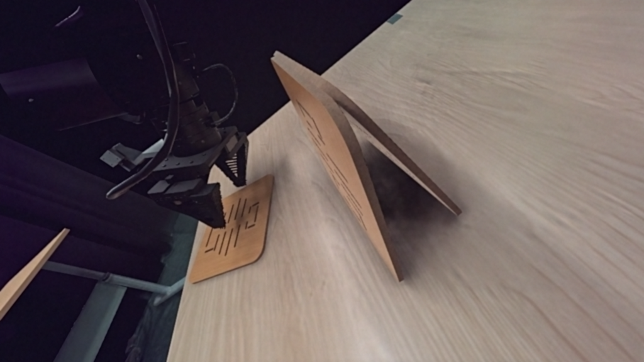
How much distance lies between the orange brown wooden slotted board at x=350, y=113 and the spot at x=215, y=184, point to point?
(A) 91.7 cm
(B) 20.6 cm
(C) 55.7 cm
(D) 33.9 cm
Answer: (B) 20.6 cm
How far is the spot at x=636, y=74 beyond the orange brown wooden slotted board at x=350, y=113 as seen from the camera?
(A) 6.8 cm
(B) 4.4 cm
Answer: (A) 6.8 cm
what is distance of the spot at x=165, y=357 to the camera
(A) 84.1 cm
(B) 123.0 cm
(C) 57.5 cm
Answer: (B) 123.0 cm
